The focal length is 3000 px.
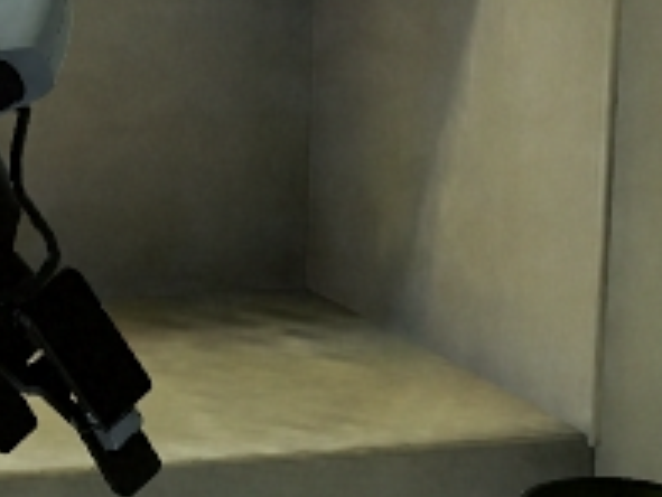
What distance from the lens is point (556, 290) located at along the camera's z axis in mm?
2400

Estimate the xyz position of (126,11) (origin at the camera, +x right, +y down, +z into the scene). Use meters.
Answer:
(-0.187, -0.216, 2.737)

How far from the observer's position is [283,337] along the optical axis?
2.65 metres

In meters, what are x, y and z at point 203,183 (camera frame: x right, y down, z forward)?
(-0.119, -0.061, 2.799)

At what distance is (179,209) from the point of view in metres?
2.80

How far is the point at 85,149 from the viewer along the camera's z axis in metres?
2.75

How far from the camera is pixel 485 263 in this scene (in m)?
2.51

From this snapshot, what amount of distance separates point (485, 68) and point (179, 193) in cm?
41.6

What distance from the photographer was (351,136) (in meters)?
2.74

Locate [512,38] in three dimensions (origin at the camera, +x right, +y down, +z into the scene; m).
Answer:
(0.147, -0.170, 2.443)

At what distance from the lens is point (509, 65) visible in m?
2.45

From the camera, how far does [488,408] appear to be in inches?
95.72

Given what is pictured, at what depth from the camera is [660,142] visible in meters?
2.25
